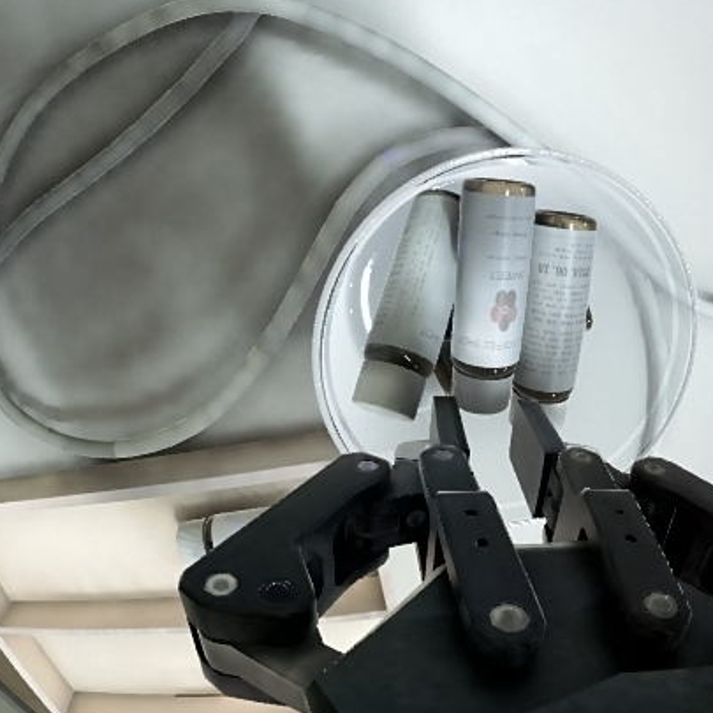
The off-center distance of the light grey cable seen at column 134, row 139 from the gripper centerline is 12.4 centimetres to the left.
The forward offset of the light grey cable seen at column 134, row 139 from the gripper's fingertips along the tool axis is 3.1 centimetres.
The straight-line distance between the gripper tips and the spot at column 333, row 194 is 10.0 centimetres.
